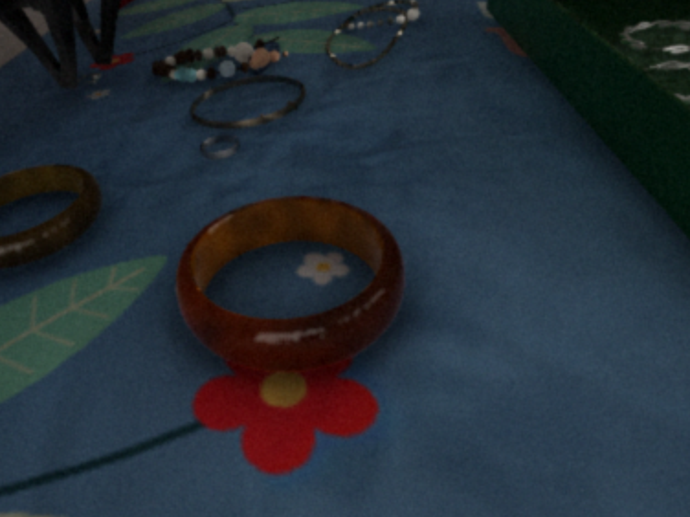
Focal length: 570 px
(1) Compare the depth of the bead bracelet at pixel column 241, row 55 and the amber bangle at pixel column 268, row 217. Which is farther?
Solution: the bead bracelet
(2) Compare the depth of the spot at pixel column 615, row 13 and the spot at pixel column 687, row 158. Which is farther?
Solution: the spot at pixel column 615, row 13
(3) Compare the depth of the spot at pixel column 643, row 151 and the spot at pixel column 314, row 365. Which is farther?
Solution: the spot at pixel column 643, row 151
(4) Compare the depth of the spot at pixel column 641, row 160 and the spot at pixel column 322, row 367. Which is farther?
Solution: the spot at pixel column 641, row 160
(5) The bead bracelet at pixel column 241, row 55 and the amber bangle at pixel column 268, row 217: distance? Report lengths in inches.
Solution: 9 in
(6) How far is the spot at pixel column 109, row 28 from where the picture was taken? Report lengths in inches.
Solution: 15 in
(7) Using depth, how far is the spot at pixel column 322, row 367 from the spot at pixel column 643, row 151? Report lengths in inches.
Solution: 6 in
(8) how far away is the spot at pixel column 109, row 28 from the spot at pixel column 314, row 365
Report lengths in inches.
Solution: 13 in
